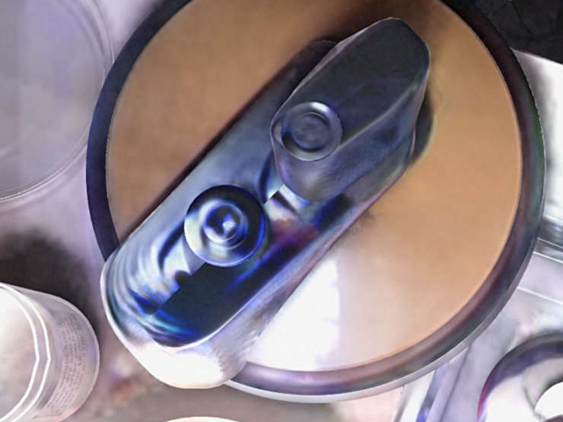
estimated 3D distance, point [137, 224] to point [496, 307]: 0.227 meters.
point [496, 307] distance from viewpoint: 0.771 meters.
point [149, 62] to point [494, 385] dist: 0.319 meters.
point [137, 224] distance from lens: 0.770 meters.
range to point [149, 62]: 0.784 meters.
depth of point [494, 385]: 0.853 meters.
depth reading for point [305, 303]: 0.749 meters.
